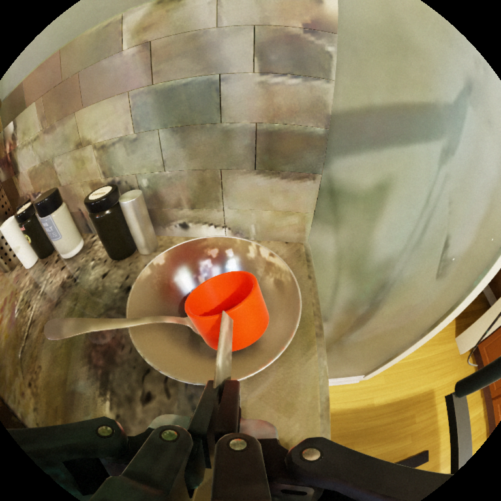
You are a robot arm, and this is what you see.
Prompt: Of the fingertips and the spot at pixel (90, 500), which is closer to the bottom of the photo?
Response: the spot at pixel (90, 500)

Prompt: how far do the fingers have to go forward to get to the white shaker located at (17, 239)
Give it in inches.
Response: 3.7

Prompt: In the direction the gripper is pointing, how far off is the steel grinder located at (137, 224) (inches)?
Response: 4.9

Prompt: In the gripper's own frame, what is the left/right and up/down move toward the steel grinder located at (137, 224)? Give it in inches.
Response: 4.6 to the left and 4.3 up

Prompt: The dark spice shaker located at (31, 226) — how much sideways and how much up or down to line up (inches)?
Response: 13.0 to the left and 4.5 up

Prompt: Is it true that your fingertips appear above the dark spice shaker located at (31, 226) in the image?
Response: no

